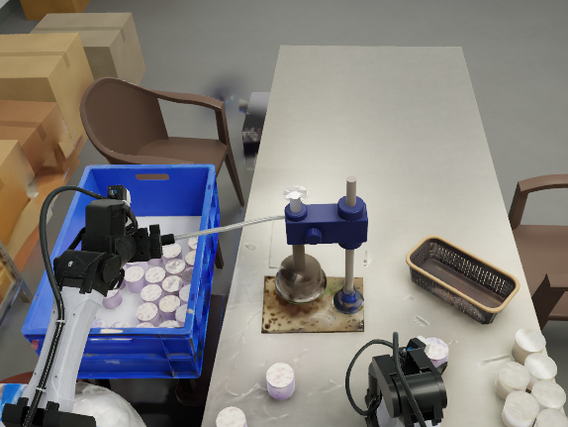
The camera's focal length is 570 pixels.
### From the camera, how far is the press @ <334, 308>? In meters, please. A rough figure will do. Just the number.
1.5

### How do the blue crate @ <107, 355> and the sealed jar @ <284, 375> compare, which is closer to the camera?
sealed jar

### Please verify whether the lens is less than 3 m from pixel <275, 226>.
yes

